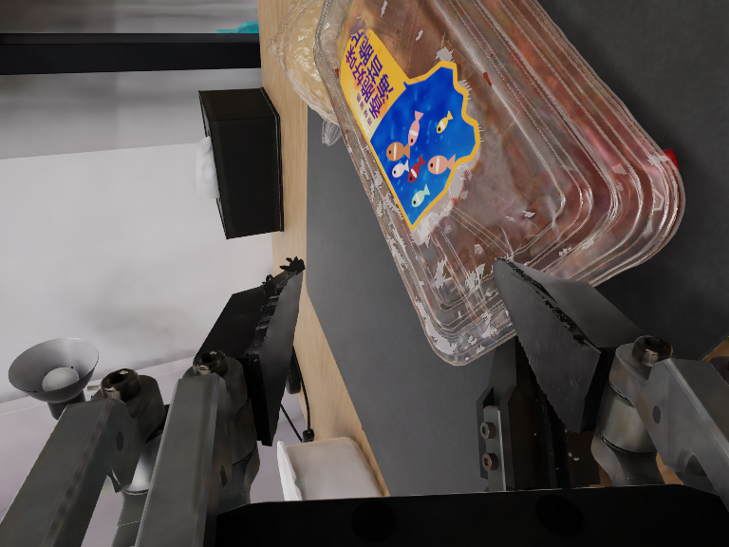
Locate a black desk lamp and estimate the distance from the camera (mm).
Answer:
(61,359), 749 mm

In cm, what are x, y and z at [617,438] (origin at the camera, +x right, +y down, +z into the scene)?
(4.4, 2.9, 7.3)

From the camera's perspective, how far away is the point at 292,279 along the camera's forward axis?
10.7 cm

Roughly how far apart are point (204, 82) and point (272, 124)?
387mm

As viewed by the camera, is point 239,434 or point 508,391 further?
point 508,391

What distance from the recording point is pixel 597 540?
42 mm

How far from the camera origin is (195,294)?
3.007 feet

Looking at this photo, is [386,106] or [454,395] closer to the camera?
[386,106]

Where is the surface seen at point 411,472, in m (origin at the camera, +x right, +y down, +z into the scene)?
(0.041, 0.173, 0.368)

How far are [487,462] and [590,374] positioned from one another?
84 mm

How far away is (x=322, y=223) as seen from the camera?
1.583 ft

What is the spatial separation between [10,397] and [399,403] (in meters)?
0.98

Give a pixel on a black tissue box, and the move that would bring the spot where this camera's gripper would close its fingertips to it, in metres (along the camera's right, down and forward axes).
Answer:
[236, 124], offset (-0.183, -0.198, 0.435)

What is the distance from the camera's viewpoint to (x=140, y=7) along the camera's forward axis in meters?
1.17

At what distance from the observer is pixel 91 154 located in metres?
0.65

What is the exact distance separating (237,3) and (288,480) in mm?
1350

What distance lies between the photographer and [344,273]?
441 millimetres

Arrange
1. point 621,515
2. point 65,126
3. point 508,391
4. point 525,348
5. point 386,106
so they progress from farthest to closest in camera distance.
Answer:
point 65,126 → point 386,106 → point 508,391 → point 525,348 → point 621,515

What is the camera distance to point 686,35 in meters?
0.11
